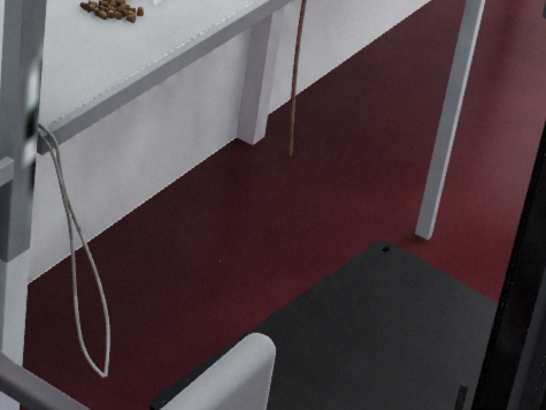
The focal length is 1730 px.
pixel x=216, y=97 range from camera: 3.1 meters.
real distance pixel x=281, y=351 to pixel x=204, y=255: 0.7 meters.
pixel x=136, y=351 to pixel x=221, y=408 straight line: 1.3 meters.
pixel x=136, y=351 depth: 2.7 meters.
